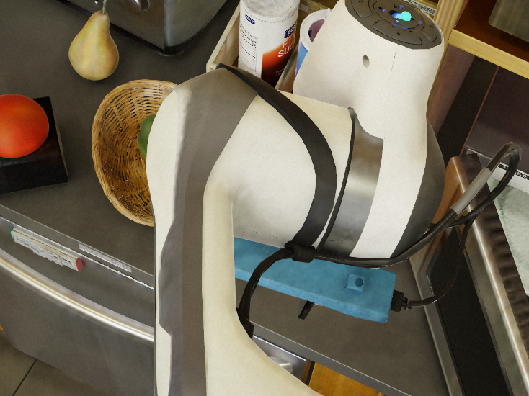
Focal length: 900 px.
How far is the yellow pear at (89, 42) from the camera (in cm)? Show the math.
Actual size ≈ 6.1 cm
Edges: (69, 47), (111, 37)
Apparent size = sqrt((111 - 69)^2 + (47 - 37)^2) = 43 px
Depth = focal length * actual size / apparent size = 900 * 6.1 / 43 = 127.7 cm
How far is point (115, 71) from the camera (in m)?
1.303
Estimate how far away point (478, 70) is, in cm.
140.2
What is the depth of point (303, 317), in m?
0.834
